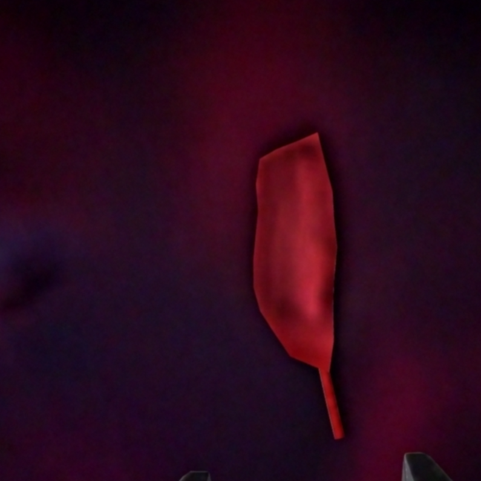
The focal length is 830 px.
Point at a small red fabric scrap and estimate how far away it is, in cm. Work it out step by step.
Position in the image: (307, 194)
Endpoints: (254, 288), (333, 285)
Size in pixels = √((333 − 254)² + (288 − 285)²) = 79 px
Real size ≈ 1.6 cm
Distance = focal length × real size / size in pixels = 830 × 1.6 / 79 = 16.8 cm
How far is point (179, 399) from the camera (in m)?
0.168
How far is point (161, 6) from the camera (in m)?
0.170
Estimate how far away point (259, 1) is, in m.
0.168
